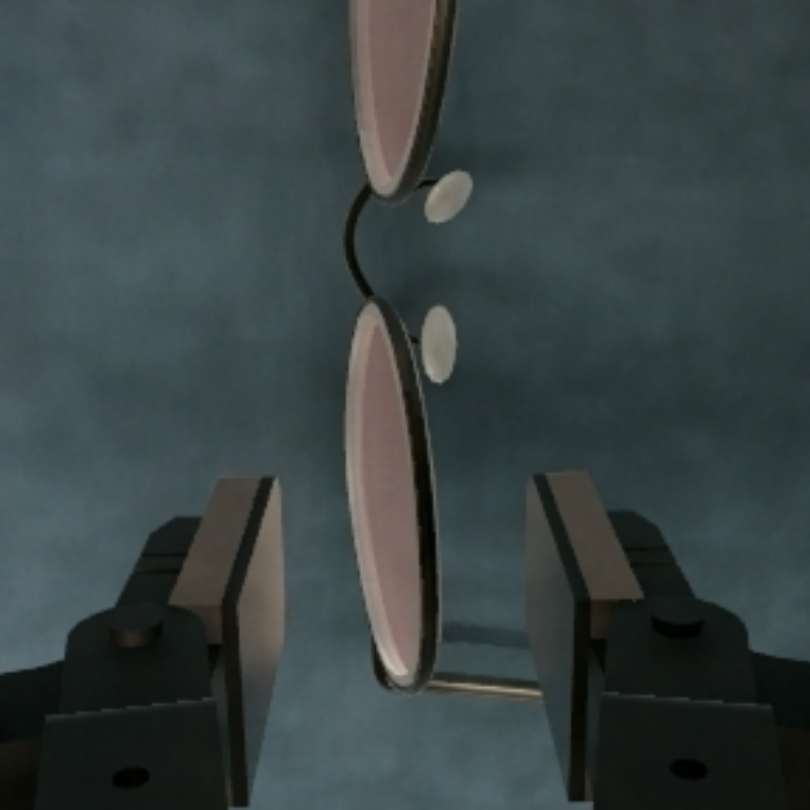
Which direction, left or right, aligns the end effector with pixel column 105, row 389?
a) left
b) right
a
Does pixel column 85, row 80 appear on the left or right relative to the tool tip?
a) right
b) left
b
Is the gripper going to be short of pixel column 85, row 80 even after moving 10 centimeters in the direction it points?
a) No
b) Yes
a
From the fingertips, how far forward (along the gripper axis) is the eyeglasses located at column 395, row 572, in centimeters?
1.4 centimeters.
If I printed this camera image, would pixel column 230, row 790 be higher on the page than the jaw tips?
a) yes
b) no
b
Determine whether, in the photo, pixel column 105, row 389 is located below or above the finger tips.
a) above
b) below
a
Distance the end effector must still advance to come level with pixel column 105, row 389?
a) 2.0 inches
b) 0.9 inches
a
